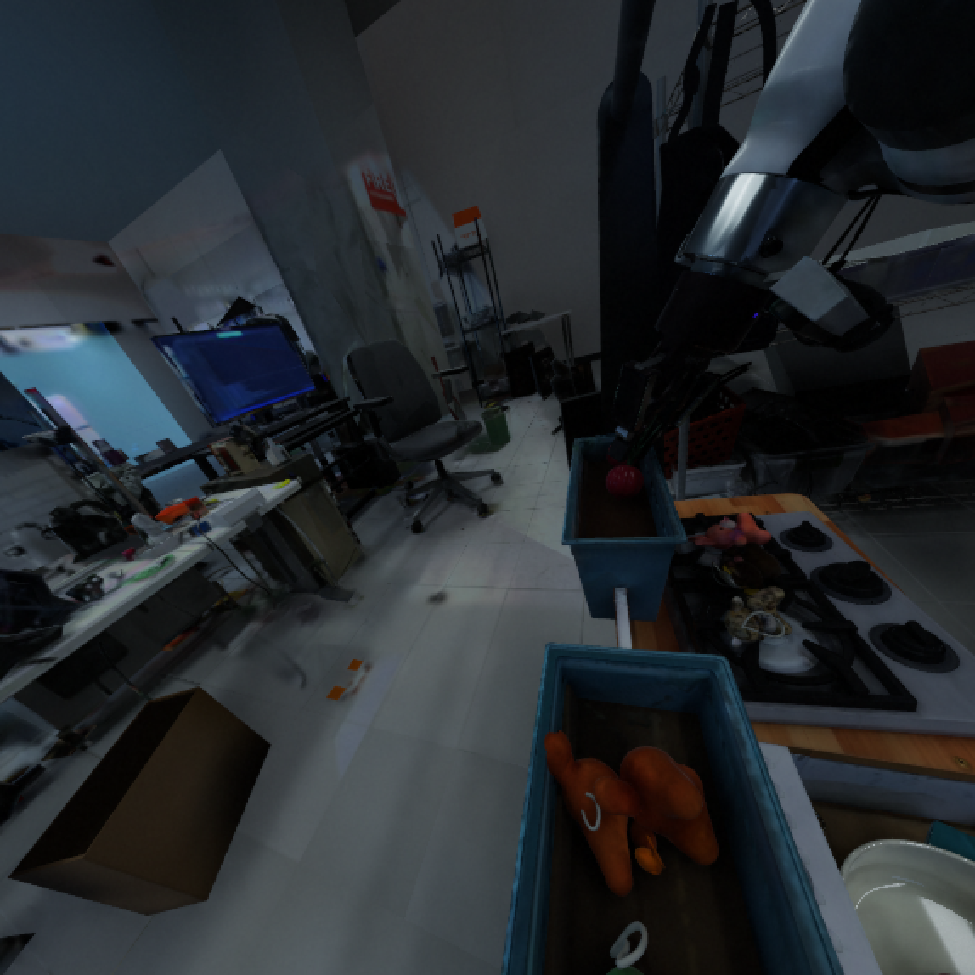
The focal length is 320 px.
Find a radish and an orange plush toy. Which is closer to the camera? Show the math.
Radish: at (624, 486), depth ≈ 37.3 cm
Orange plush toy: at (690, 829), depth ≈ 14.4 cm
Comparison: 14.4 < 37.3
Closer to the camera: orange plush toy
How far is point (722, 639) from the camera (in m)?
0.342
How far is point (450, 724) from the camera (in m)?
0.934
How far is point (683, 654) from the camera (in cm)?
18.8
